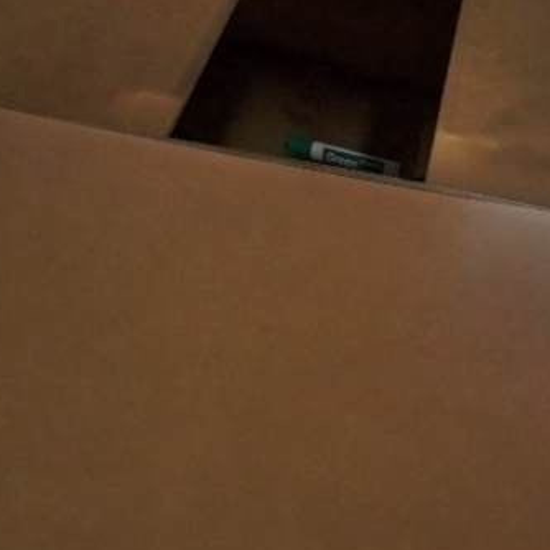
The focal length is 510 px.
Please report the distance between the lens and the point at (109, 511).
around 0.100 m
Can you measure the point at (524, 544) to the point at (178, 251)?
around 0.123 m
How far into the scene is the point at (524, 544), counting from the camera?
around 0.088 m
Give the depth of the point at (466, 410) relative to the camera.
around 0.114 m
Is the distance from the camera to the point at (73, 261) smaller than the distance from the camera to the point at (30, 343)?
nope
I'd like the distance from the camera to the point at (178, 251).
around 0.167 m
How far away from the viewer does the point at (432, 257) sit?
around 0.167 m
